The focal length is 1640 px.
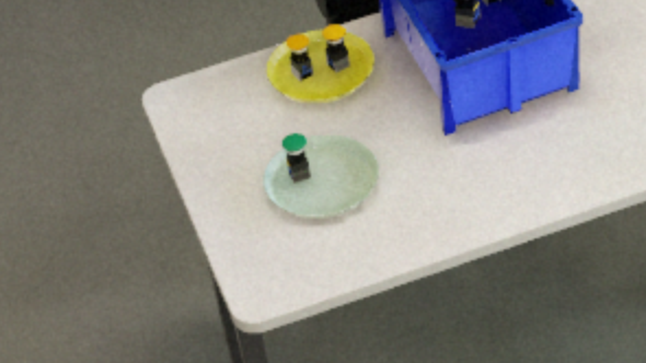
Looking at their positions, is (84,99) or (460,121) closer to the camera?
(460,121)

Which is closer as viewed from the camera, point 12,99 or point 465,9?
point 465,9

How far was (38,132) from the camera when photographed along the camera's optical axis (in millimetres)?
3970

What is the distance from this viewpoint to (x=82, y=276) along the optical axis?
3.602 metres

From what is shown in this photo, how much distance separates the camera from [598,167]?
2.628 m

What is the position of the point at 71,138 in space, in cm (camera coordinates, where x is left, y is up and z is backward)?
(60.8, 10.4, -393.9)

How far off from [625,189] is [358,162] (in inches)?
16.93

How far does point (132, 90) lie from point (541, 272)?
3.848 ft

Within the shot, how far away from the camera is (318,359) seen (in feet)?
11.013

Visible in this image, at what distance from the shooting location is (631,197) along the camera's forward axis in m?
2.581

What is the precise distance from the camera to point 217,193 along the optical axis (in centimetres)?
268.4

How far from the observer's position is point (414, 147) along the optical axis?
8.887 feet

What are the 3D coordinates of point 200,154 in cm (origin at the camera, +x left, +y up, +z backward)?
(20.7, 4.6, -275.7)

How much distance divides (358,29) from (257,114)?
271mm

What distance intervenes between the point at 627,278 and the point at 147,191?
43.61 inches

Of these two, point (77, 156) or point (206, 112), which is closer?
point (206, 112)

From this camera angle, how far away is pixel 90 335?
347.4 centimetres
